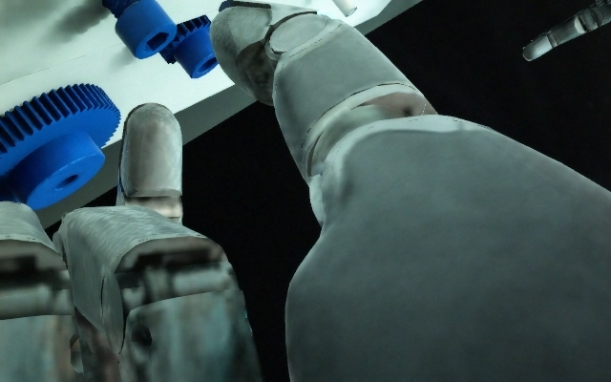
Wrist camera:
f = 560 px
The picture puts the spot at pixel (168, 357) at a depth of 60 mm.
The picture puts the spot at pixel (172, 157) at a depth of 139 mm.
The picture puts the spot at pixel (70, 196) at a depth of 320 mm.
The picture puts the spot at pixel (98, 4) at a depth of 134 mm.
